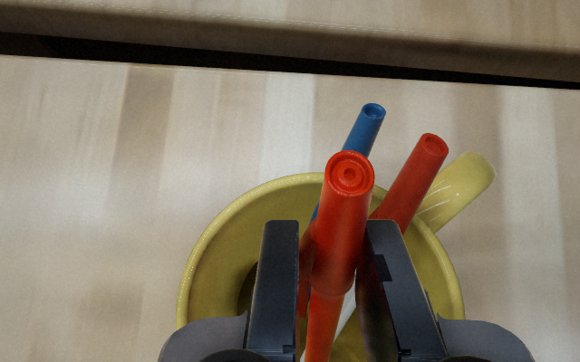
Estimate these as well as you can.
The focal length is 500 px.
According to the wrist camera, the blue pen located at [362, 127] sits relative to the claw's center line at 13mm up.
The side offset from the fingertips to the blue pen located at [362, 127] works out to 12mm right.
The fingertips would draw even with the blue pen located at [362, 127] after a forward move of 40mm.
